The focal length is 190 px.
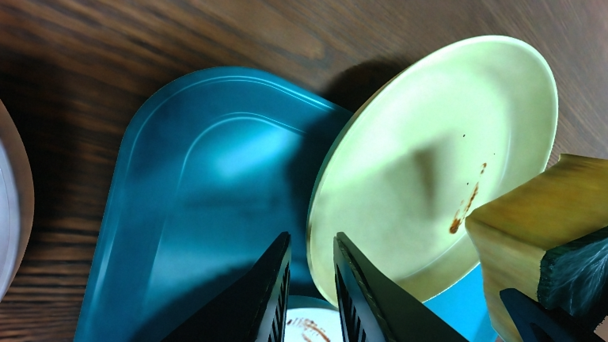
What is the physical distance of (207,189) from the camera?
0.099 meters

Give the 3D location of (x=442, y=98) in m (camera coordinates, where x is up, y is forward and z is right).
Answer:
(0.042, 0.113, 0.080)

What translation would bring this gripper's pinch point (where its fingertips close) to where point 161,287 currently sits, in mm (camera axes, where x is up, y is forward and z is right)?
(-26, 7, -78)

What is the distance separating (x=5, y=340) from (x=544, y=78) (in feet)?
0.967

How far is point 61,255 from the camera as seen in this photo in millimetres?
86

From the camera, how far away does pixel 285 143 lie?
0.109 metres

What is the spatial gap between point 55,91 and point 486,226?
0.569ft

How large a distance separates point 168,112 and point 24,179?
0.049 m

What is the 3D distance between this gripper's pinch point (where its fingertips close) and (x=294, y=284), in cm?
5.8

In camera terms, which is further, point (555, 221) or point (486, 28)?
point (486, 28)

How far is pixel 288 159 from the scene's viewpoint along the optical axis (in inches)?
4.41

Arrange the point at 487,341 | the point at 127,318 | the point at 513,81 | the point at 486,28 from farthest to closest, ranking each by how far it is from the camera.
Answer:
the point at 487,341 → the point at 486,28 → the point at 513,81 → the point at 127,318

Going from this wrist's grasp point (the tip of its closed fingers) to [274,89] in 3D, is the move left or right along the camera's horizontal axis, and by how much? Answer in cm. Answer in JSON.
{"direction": "left", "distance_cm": 1.7}

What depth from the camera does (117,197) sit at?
2.89 inches

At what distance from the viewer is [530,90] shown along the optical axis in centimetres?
11.7

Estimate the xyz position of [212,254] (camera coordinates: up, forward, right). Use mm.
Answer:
(-46, 107, -51)

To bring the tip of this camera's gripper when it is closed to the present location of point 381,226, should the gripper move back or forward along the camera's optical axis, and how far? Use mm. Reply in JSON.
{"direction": "forward", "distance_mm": 43}

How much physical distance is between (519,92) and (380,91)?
0.112 meters

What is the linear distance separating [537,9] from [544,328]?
25.1cm

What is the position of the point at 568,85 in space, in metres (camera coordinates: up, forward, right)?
(0.097, 0.219, 0.298)

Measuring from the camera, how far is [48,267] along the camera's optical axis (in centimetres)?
8.6

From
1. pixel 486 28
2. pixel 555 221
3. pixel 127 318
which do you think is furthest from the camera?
pixel 486 28

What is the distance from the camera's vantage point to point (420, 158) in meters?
0.125

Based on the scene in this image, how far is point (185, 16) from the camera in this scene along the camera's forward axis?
8.5cm

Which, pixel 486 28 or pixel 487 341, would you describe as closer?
pixel 486 28

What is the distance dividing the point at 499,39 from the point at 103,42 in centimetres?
16.7

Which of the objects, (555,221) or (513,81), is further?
(513,81)
